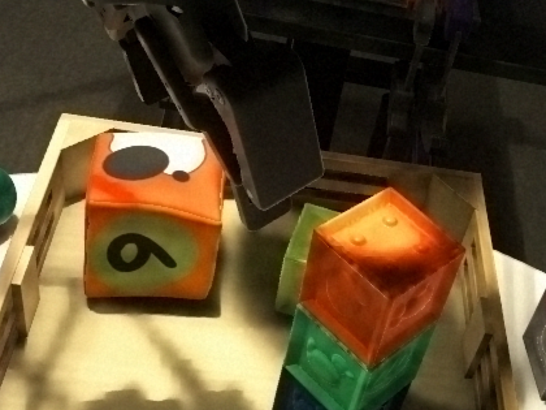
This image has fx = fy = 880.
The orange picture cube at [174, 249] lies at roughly 546mm from the camera.
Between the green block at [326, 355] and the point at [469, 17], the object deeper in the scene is the point at [469, 17].
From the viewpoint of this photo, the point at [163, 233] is 537mm away.
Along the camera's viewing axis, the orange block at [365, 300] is 409mm out.
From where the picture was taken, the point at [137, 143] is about 567mm away.
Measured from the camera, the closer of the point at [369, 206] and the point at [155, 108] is the point at [369, 206].
